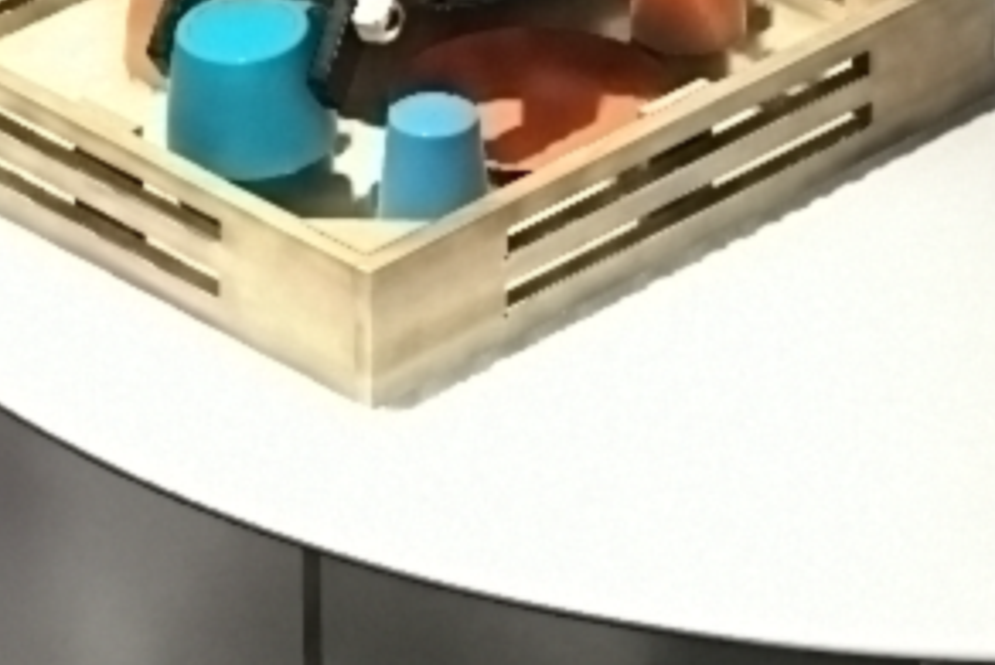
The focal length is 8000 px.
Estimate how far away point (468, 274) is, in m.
2.59
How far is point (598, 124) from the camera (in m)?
2.73
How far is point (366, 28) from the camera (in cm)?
266.0
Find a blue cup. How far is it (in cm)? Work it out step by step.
Pixel: (250, 59)
Opposite edges: (167, 86), (305, 86)
Size in pixels = 305 - 167 = 138 px
True size: about 4.7 cm
Distance from the camera = focal length * true size / size in pixels = 8000 * 4.7 / 138 = 272.5 cm
